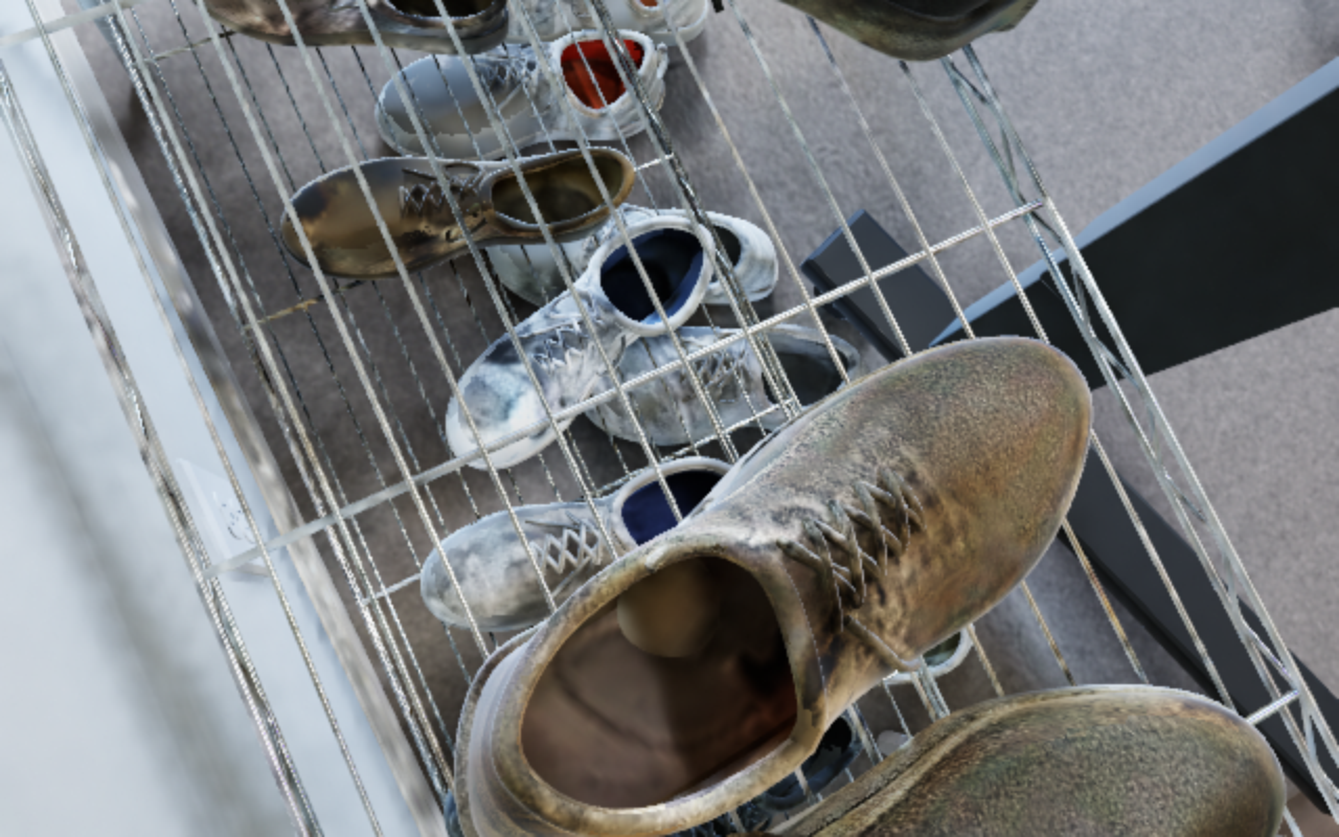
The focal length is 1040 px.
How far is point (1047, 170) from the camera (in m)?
1.139
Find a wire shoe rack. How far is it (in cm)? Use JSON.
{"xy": [237, 658], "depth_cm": 39.0}
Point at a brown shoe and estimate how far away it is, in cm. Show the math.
Position in the image: (1003, 446)
Edges: (696, 507), (851, 702)
Size in the image = √((851 − 696)² + (702 − 507)²) = 249 px
Real size ≈ 8.1 cm
Depth = focal length × real size ÷ size in the image = 1040 × 8.1 ÷ 249 = 33.8 cm
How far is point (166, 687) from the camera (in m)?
0.446
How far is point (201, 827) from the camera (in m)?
0.411
